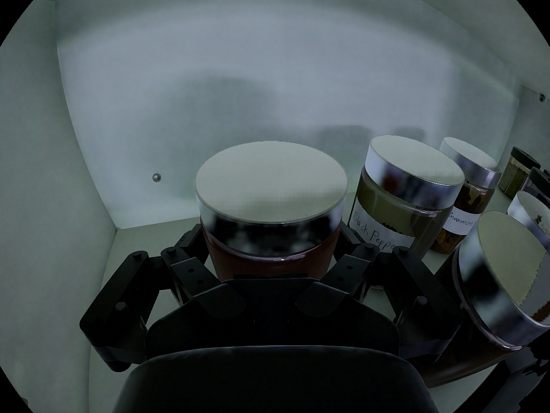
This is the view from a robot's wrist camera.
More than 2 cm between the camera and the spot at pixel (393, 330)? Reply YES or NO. YES
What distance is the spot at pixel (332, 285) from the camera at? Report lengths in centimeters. about 7.0 cm
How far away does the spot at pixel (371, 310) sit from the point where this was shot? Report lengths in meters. about 0.064 m
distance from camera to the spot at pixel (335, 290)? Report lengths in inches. about 2.5 in
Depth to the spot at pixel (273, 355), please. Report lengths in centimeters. about 2.5 cm
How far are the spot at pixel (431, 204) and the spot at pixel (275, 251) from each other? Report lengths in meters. about 0.101 m
